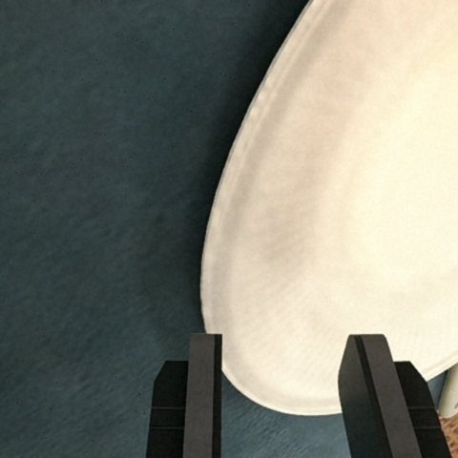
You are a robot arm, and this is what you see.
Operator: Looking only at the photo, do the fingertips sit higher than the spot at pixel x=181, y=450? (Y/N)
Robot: Y
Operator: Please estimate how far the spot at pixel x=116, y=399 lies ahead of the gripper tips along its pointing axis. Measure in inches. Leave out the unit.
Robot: 0.6
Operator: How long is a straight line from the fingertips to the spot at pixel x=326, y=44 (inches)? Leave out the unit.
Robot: 2.7
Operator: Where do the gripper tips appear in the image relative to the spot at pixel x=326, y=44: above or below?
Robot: below
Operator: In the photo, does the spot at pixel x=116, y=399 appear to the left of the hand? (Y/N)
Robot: Y
